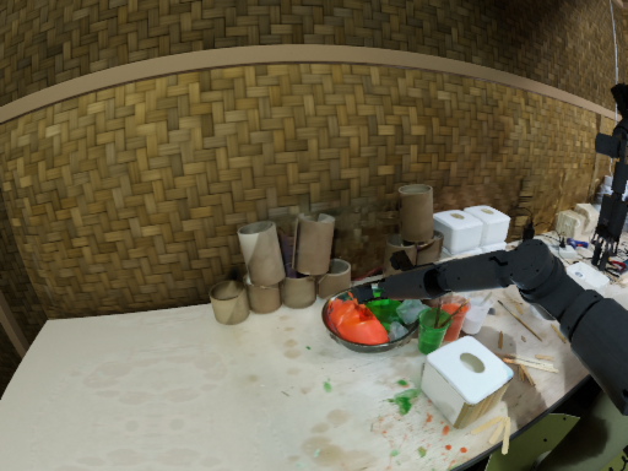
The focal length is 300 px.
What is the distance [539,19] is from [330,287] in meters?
1.304

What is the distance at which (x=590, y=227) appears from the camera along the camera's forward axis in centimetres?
106.9

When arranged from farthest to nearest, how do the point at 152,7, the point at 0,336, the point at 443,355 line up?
the point at 0,336
the point at 152,7
the point at 443,355

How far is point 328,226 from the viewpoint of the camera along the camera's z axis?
711 millimetres

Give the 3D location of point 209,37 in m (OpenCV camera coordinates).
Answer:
(-0.249, -0.470, 0.588)

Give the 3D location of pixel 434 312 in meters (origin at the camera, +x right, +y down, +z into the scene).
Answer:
(0.255, 0.162, 0.594)

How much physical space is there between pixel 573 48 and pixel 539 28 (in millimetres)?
305

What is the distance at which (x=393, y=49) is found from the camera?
0.705 m

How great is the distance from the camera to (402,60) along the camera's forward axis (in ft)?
2.264

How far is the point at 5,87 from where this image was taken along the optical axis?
44.8 centimetres

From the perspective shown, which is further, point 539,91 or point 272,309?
point 539,91

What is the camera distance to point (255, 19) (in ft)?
1.959

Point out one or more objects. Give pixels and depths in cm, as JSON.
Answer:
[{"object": "white tissue box", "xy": [438, 393], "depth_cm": 44.5}, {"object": "green cup", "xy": [429, 336], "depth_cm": 55.3}, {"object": "tall cardboard tube", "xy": [256, 263], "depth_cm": 68.1}]

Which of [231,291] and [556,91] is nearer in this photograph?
[231,291]

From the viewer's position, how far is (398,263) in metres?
0.482

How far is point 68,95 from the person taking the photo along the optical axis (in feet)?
1.665

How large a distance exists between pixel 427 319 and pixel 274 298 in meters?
0.367

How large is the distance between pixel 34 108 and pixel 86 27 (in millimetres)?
239
